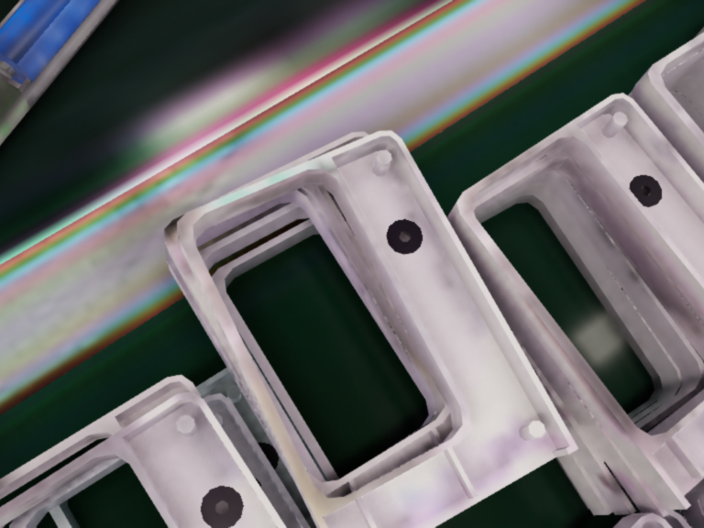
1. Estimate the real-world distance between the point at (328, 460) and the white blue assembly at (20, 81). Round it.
Approx. 0.16 metres.
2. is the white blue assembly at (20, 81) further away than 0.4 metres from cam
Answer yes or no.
No.
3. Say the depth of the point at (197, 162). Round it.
Approx. 0.27 metres.
